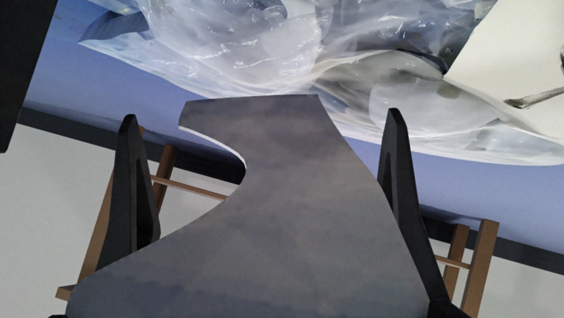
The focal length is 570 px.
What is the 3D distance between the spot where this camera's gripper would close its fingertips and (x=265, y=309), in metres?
0.007

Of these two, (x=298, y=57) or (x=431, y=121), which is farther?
(x=431, y=121)

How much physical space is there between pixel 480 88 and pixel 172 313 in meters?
0.54

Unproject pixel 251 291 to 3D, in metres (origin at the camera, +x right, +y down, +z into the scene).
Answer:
(-0.006, 0.027, 0.119)

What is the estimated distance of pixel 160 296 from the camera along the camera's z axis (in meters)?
0.12

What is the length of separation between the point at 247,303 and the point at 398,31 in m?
0.51

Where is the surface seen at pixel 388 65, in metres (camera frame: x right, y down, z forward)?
(0.115, -0.102, 0.625)

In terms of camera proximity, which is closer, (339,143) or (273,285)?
(273,285)

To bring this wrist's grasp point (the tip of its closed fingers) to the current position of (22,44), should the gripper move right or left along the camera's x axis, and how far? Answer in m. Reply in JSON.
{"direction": "left", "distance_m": 0.123}

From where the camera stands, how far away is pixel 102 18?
840mm

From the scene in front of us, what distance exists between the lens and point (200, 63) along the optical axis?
676 mm

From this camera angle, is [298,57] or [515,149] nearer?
[298,57]

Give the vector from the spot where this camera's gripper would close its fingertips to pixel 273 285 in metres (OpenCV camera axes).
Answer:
(0.004, -0.006, 0.012)

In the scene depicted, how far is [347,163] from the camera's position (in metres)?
0.17

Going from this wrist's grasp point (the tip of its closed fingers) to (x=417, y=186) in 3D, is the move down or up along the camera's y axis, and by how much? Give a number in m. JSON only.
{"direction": "down", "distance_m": 0.060}

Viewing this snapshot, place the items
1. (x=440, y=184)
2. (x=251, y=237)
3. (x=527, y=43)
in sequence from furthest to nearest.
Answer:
(x=440, y=184), (x=527, y=43), (x=251, y=237)

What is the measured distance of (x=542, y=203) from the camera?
1540 mm

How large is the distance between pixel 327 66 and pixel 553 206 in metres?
1.14

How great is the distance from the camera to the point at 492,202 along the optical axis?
1794 mm

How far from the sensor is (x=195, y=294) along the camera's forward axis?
118 millimetres

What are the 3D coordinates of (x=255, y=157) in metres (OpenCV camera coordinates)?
(-0.008, 0.000, 0.171)

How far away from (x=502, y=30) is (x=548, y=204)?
1.19m

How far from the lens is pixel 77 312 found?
0.373 ft

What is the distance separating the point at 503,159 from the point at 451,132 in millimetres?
340

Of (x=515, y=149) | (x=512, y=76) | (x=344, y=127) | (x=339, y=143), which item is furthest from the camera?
(x=344, y=127)

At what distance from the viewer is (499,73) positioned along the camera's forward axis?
547mm

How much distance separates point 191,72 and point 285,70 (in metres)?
0.20
